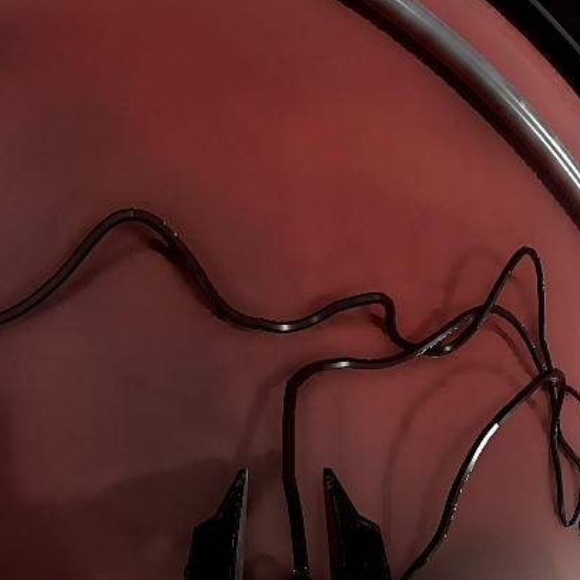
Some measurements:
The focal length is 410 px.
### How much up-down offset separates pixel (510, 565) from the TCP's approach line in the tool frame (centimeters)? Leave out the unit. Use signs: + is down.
10

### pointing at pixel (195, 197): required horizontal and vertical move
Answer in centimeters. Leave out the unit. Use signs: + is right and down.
[-4, -9]

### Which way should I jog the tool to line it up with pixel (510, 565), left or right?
right

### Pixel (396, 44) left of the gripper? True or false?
false

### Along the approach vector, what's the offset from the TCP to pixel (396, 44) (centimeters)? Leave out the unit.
19

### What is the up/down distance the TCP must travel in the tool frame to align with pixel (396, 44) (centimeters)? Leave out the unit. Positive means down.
-19

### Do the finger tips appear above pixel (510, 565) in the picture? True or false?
true

